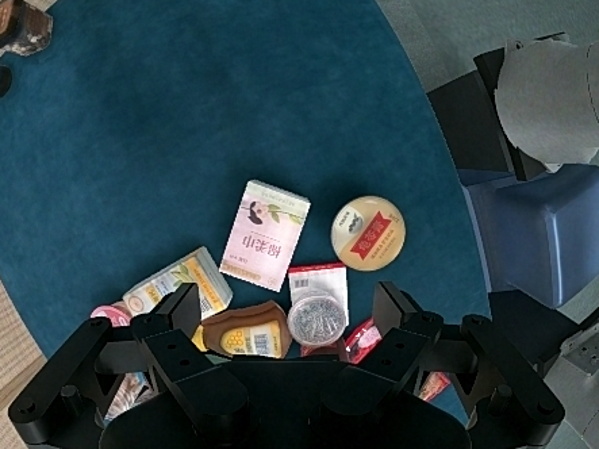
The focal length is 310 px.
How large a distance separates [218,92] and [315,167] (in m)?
0.138

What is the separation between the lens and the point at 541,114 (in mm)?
253

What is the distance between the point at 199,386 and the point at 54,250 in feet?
1.430

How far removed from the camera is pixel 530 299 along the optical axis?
22.34 inches

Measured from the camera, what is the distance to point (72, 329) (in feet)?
1.208

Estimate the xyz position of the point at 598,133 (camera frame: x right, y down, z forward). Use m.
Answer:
(0.290, -0.089, 0.191)

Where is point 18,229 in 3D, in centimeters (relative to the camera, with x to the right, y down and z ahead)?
(-42.8, 0.4, 33.5)

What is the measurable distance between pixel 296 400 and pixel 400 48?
37.3 centimetres

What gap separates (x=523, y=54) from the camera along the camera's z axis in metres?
0.262

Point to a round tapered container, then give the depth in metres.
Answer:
(356, 244), 0.304 metres

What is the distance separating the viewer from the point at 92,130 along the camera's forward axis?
0.317 m

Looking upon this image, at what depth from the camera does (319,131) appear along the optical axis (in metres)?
0.330

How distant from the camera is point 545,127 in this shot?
258 mm

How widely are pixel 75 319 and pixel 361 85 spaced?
19.99 inches

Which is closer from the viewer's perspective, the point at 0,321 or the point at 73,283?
the point at 73,283

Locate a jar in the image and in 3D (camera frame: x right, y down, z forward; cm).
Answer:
[30, 25], at (-34.5, -27.0, 23.5)

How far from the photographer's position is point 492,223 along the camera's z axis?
20.70 inches

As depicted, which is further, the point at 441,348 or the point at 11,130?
the point at 11,130

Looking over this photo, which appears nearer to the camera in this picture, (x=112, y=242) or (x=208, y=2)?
(x=208, y=2)
